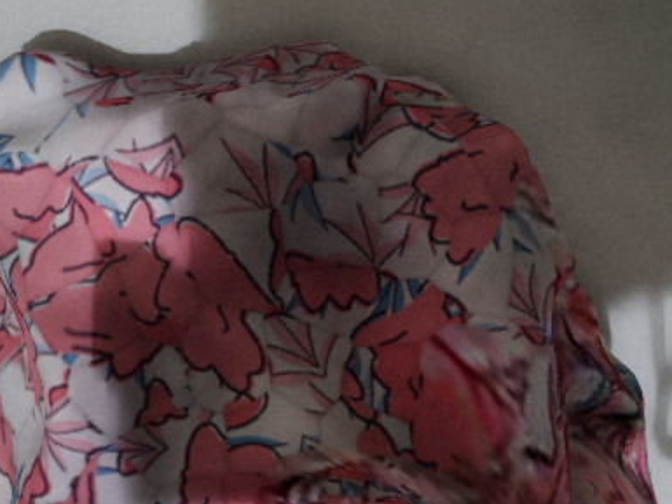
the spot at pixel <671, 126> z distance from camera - 22.5 centimetres
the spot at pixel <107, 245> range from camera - 17.9 centimetres
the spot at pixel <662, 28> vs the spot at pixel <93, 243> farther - the spot at pixel <662, 28>
